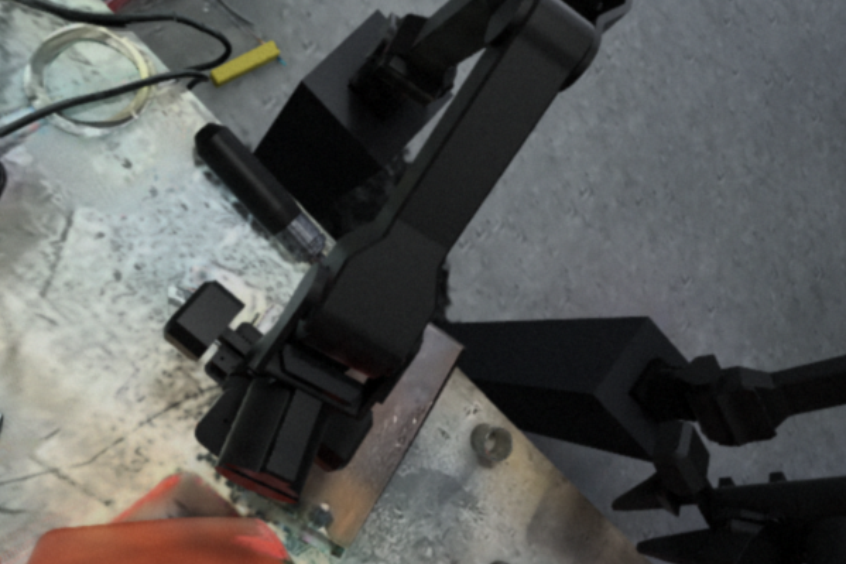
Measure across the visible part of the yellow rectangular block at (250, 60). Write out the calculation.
True span ≈ 15.8 cm
Edge pixels: (211, 80), (276, 48)
Apparent span = √((276 − 211)² + (80 − 48)²) = 72 px
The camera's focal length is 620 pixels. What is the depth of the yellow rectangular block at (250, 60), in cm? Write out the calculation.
Distance = focal length × true span ÷ apparent span = 620 × 15.8 ÷ 72 = 136.1 cm
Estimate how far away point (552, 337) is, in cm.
99.1
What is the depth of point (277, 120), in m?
0.845
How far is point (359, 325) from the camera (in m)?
0.347
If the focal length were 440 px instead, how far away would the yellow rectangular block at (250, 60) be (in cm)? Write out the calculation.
Distance = focal length × true span ÷ apparent span = 440 × 15.8 ÷ 72 = 96.6 cm
